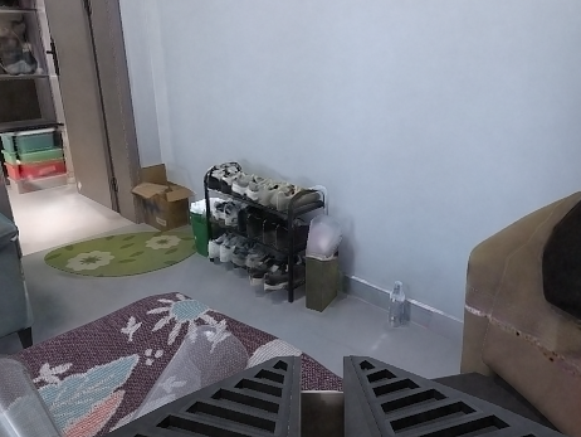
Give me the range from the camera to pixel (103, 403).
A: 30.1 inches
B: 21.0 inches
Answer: B
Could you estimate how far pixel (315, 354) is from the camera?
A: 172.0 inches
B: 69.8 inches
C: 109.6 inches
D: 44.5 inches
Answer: B
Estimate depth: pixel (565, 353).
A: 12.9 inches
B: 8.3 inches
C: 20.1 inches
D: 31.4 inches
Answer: D
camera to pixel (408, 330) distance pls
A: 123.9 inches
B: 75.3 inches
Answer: B
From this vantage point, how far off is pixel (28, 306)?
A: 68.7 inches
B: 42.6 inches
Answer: A
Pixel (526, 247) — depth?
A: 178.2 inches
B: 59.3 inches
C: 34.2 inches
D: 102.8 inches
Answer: C
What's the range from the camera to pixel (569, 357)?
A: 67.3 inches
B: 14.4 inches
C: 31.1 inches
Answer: C
